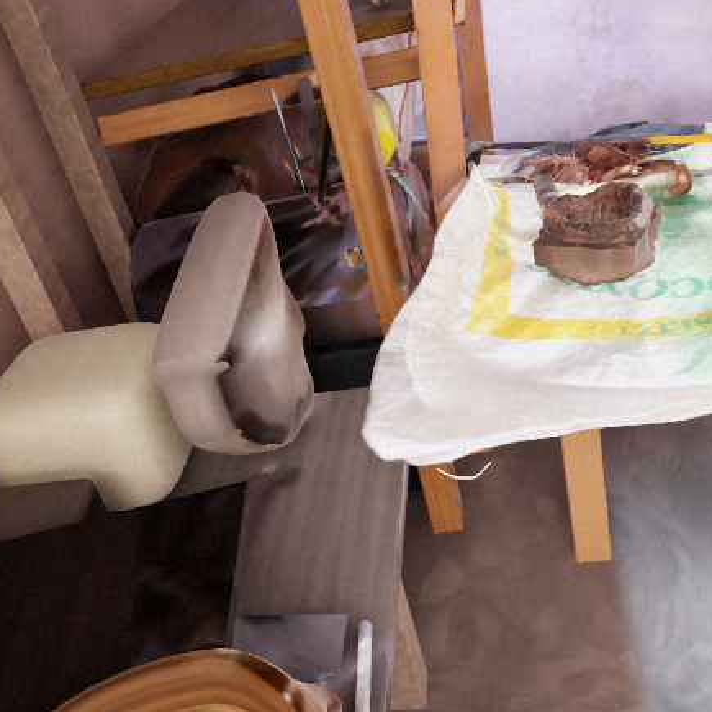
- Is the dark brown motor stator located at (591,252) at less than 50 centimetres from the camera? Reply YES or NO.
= NO.
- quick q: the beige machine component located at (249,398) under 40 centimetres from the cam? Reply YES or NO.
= NO.
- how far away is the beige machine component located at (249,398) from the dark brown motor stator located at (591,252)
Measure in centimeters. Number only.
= 38.6
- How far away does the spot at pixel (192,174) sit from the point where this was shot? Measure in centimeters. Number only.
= 121.6
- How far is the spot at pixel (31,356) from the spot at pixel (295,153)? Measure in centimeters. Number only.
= 65.2
